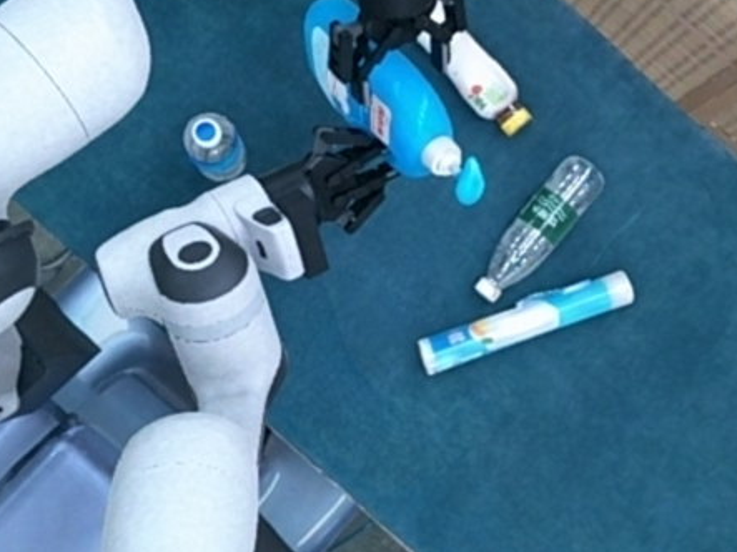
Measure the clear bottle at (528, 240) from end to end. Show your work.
Actual span ≈ 20.7 cm
Endpoints: (493, 284), (591, 164)
Span in the image = √((591 − 493)² + (284 − 164)²) = 155 px
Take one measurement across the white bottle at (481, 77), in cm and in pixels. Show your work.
Actual span ≈ 6.4 cm
Endpoints: (462, 96), (496, 63)
Span in the image = √((496 − 462)² + (96 − 63)²) = 47 px
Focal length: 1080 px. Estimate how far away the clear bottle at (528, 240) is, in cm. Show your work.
Distance = focal length × actual span / span in the image = 1080 × 20.7 / 155 = 144.2 cm
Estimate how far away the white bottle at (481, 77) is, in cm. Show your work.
Distance = focal length × actual span / span in the image = 1080 × 6.4 / 47 = 147.1 cm
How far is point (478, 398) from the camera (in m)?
1.46
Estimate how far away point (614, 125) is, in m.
1.52
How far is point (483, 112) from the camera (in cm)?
145.5
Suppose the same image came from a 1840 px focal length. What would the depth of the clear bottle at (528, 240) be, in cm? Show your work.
Distance = focal length × actual span / span in the image = 1840 × 20.7 / 155 = 245.7 cm
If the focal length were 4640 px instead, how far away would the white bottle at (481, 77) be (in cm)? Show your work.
Distance = focal length × actual span / span in the image = 4640 × 6.4 / 47 = 631.8 cm
